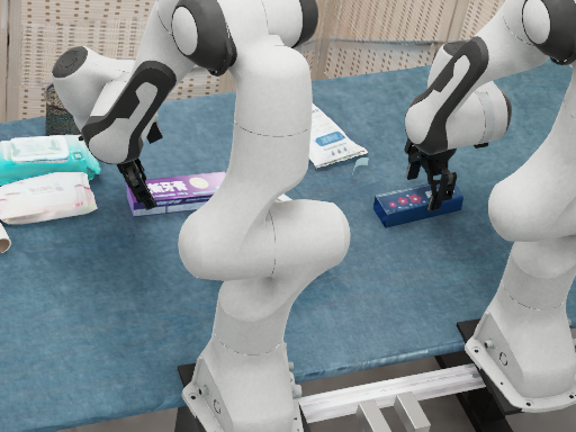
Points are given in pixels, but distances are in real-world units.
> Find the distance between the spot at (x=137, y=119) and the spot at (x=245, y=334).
37 cm.
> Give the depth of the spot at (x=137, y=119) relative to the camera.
248 cm.
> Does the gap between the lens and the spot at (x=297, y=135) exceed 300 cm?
No.
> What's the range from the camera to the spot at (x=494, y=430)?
356 cm.
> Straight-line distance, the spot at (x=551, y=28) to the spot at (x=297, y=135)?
40 cm.
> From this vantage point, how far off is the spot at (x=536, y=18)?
231 cm.
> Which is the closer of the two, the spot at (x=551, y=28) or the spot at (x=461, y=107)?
The spot at (x=551, y=28).
